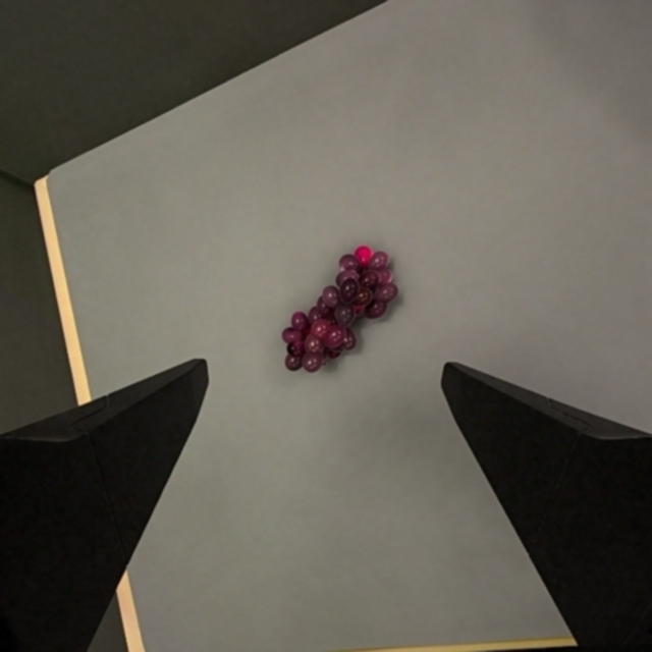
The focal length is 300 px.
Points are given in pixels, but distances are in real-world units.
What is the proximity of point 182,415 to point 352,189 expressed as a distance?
281 millimetres

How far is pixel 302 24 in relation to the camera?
927 mm

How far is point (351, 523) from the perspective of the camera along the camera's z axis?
11.41 inches

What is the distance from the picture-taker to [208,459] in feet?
1.072

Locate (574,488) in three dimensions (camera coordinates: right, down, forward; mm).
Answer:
(52, 34, 63)

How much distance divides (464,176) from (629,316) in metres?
0.183

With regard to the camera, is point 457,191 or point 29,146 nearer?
point 457,191

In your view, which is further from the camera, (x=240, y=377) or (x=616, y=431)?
(x=240, y=377)

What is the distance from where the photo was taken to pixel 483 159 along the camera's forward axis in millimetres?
279

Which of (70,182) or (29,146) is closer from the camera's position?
(70,182)

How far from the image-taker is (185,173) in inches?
13.77

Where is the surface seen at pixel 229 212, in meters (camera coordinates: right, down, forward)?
(-0.108, -0.127, 0.335)

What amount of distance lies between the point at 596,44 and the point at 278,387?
1.399 feet

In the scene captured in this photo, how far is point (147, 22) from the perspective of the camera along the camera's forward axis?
2.694 ft

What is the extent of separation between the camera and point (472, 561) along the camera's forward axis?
26.6 centimetres

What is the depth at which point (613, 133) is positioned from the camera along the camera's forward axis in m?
0.257

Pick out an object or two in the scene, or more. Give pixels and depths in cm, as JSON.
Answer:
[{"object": "dark purple grapes", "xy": [313, 350], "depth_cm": 26.3}]

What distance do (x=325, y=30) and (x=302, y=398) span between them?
121.4cm
